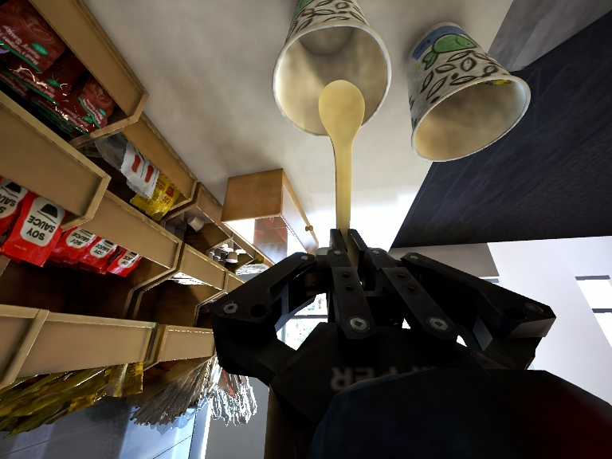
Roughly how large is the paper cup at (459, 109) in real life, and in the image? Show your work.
Real size ≈ 12.4 cm
Edge pixels: (404, 62), (496, 140)
Size in pixels = sqrt((496 - 404)^2 + (140 - 62)^2) = 121 px
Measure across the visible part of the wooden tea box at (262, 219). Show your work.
Real size ≈ 15.0 cm
Edge pixels: (236, 234), (299, 201)
Size in pixels = sqrt((299 - 236)^2 + (234 - 201)^2) = 71 px
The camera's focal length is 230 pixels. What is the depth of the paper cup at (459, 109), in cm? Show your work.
Depth = focal length * real size / size in pixels = 230 * 12.4 / 121 = 23.6 cm
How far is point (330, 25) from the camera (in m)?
0.139
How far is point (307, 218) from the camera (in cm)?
58.3
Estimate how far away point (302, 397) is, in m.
0.058
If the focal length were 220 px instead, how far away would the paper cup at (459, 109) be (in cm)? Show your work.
Depth = focal length * real size / size in pixels = 220 * 12.4 / 121 = 22.5 cm
